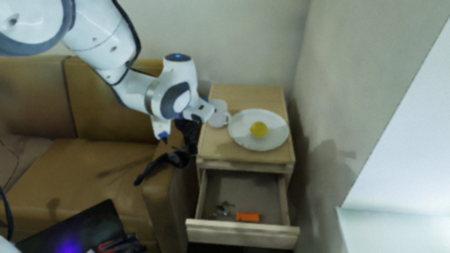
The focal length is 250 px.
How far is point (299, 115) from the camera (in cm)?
136.5
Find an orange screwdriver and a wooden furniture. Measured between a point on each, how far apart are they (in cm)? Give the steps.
Orange screwdriver: at (245, 215), depth ~ 96.3 cm
Wooden furniture: at (285, 168), depth ~ 99.5 cm
Offset across the image ~ 23.7 cm
Depth offset = 99.5 - 96.3 = 3.2 cm
Distance = sqrt(offset across the image**2 + depth offset**2) = sqrt(23.7**2 + 3.2**2) = 23.9 cm
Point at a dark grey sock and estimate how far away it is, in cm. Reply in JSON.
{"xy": [183, 160], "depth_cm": 106.2}
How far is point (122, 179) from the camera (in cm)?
123.6
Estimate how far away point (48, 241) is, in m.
0.737
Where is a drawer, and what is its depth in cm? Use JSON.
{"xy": [259, 234], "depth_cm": 86.8}
